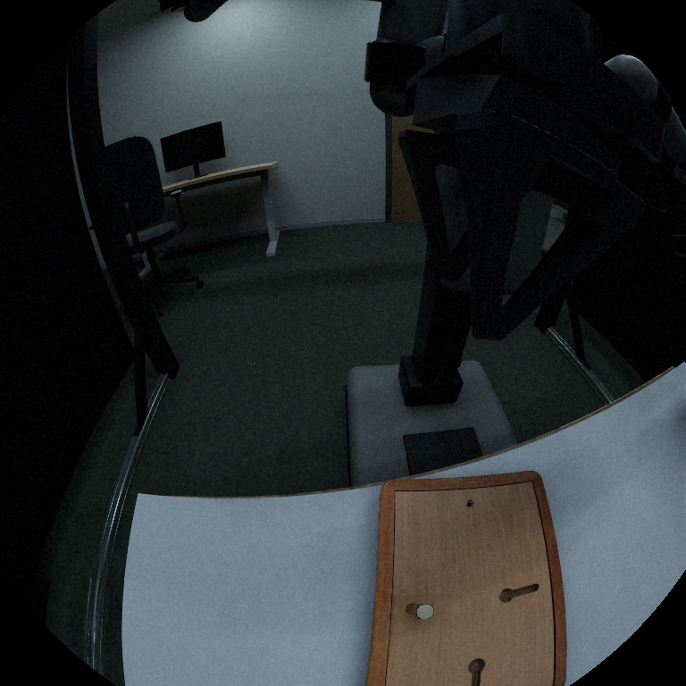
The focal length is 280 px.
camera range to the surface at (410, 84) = 0.09 metres
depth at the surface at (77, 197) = 0.62 metres
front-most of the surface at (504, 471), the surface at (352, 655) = The surface at (352, 655)
